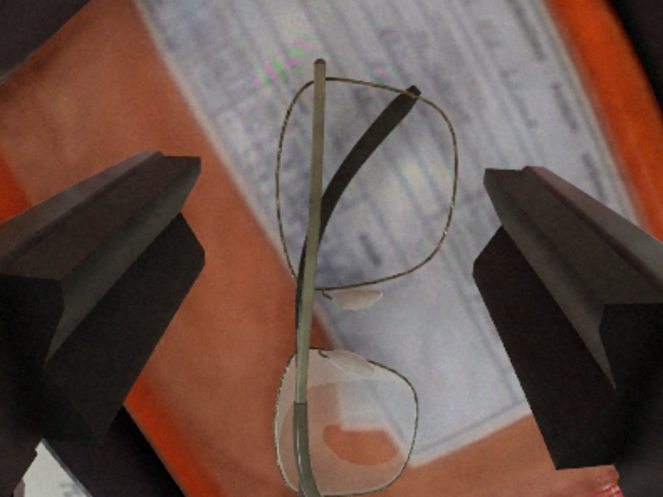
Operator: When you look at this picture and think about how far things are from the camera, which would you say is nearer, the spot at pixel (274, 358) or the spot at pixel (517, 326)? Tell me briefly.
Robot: The spot at pixel (517, 326) is in front.
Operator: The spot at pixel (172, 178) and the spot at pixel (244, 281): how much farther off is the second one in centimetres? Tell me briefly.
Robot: My estimate is 6.4 cm.
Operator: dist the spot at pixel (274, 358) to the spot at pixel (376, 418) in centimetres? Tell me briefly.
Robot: approx 3.4 cm
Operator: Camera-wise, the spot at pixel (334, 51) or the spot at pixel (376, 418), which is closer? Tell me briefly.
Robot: It looks like the spot at pixel (334, 51) is nearer.
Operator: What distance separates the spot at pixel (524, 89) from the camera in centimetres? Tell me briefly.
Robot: Roughly 13.0 cm.
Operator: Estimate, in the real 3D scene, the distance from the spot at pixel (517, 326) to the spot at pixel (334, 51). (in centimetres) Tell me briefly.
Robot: 8.5 cm
